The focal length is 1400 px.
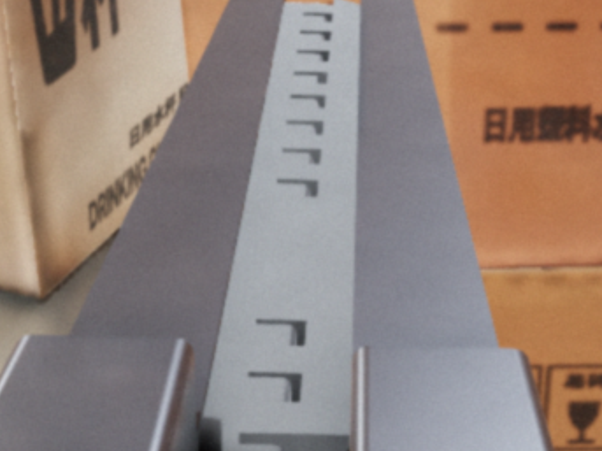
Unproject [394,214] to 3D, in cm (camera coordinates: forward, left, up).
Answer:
(6.4, -0.4, 0.0)

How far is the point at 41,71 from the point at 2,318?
77mm

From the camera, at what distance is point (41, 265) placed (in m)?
0.435

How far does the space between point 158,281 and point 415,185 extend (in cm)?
1.5

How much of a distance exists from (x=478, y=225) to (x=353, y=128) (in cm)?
14.9

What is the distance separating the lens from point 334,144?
7.2 centimetres

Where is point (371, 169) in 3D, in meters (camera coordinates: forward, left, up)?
(0.069, -0.003, 0.003)

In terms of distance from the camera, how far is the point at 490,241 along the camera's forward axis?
8.78 inches

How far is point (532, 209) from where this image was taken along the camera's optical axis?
220 mm

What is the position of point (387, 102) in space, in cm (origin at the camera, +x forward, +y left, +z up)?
(7.8, -0.5, 0.7)

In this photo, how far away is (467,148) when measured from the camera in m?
0.214

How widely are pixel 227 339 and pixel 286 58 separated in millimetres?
34

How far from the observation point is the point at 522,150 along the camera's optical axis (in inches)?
8.44

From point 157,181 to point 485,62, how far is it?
145 mm

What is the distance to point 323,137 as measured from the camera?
0.073 m

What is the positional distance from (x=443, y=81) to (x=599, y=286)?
46 millimetres

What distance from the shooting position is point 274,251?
0.061 metres

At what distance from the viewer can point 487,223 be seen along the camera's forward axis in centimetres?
22.1
